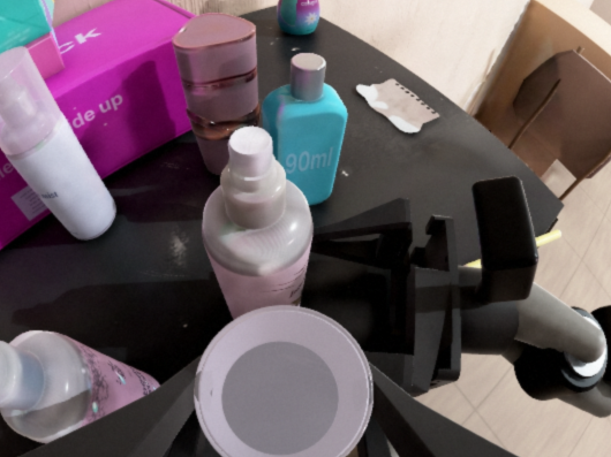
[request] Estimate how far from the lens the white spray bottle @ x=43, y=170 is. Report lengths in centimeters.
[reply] About 19.5 cm
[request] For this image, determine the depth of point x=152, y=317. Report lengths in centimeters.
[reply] About 24.9 cm
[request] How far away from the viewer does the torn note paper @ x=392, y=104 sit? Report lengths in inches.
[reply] About 15.6 in
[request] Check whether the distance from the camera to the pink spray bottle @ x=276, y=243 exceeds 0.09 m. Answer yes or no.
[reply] Yes
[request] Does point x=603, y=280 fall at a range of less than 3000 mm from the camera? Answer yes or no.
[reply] Yes
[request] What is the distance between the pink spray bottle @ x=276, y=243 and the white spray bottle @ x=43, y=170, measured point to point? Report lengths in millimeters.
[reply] About 182 mm
